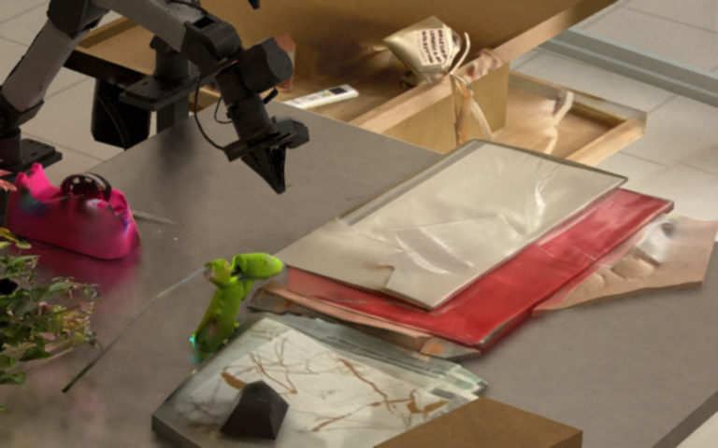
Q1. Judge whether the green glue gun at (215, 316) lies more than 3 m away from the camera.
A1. Yes.

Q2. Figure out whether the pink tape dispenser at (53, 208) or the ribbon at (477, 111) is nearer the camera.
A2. The pink tape dispenser.

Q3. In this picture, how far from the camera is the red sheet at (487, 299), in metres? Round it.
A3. Approximately 4.1 m.

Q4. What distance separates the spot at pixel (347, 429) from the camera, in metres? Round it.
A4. Approximately 3.8 m.

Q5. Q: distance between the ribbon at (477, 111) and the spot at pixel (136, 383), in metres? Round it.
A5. Approximately 1.9 m.

